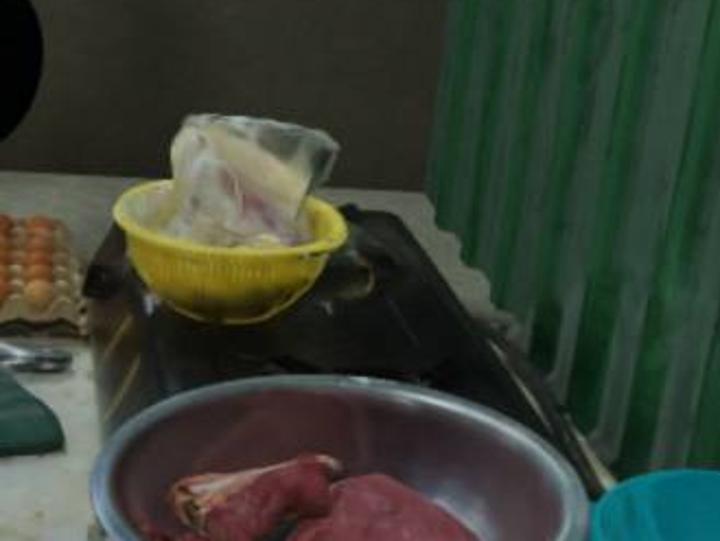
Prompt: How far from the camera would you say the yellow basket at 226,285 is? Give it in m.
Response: 1.26 meters

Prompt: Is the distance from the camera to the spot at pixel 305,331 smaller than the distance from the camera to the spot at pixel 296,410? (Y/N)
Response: N

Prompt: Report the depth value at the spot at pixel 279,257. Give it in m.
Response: 1.24 meters

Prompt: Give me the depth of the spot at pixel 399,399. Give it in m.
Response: 1.04 meters

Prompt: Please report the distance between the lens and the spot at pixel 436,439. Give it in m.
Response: 1.03 meters

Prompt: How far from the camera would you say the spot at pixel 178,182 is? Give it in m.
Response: 1.34 meters

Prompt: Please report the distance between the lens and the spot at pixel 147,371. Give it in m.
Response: 1.23 meters

